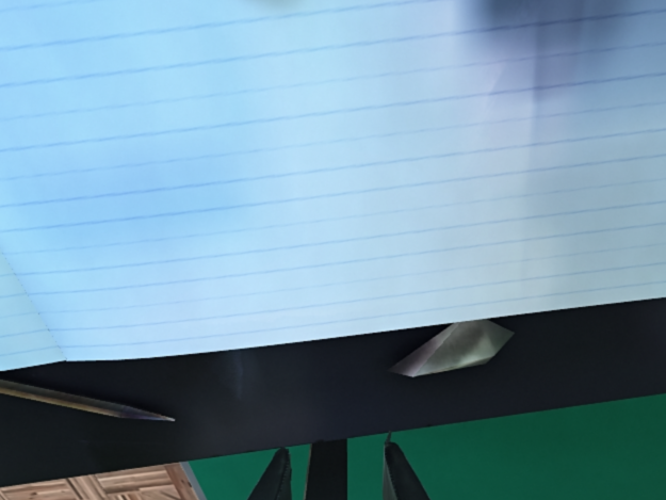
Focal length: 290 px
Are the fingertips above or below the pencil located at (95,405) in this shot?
The fingertips appear below the pencil located at (95,405) in the shot.
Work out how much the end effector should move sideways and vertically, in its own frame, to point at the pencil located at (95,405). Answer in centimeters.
The sideways and vertical offset from the gripper's axis to the pencil located at (95,405) is 13.6 centimeters to the left and 3.9 centimeters down.
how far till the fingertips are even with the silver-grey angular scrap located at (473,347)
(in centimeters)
5.4 centimeters ahead.
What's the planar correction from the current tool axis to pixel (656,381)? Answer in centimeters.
To center pixel (656,381) on the tool axis, the gripper moves 17.5 centimeters to the right and 2.6 centimeters down.
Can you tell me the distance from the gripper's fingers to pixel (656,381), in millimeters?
Approximately 188 millimeters.
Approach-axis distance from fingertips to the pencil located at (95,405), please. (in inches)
That'd be 2.4 inches.
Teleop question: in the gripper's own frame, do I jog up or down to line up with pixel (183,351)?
For pointing at pixel (183,351), the required vertical shift in the gripper's frame is up.
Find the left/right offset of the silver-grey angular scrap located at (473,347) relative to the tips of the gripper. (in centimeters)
Probably 6.4 centimeters to the right.
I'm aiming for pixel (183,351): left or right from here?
Confirmed: left.
